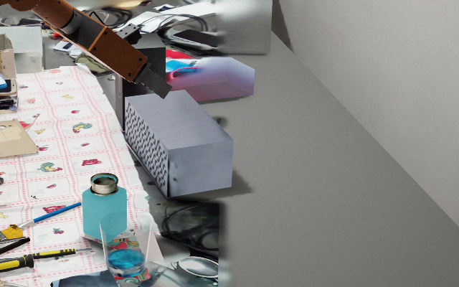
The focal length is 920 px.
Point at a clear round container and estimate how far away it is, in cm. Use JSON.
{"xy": [124, 232], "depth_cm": 140.1}
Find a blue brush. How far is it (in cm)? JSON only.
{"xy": [24, 224], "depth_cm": 147.1}
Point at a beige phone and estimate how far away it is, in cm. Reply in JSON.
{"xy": [10, 90], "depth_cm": 186.8}
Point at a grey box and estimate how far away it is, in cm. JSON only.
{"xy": [168, 146], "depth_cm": 155.6}
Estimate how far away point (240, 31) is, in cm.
233.9
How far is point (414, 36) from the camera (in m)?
1.959
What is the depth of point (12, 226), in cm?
146.4
